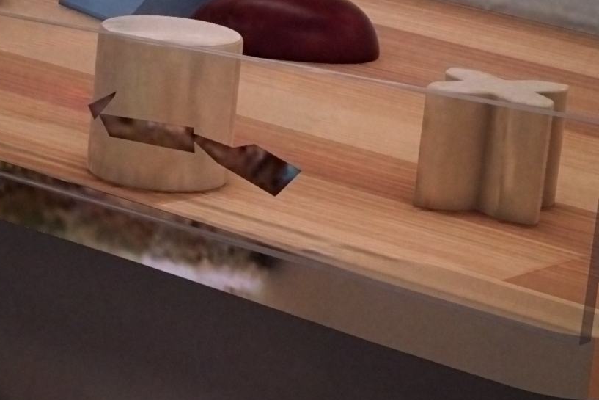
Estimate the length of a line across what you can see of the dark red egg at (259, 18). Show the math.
True size ≈ 4.5 cm
Endpoints: (191, 13), (375, 29)
Size in pixels = √((375 - 191)² + (29 - 13)²) = 185 px
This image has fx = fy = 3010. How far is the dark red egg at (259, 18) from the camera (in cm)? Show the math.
Depth = focal length · true size / size in pixels = 3010 · 4.5 / 185 = 73.2 cm
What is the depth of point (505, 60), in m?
0.755
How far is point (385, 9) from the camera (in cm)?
80.7
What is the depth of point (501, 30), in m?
0.794
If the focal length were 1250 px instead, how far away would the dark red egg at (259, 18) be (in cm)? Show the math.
Depth = focal length · true size / size in pixels = 1250 · 4.5 / 185 = 30.4 cm
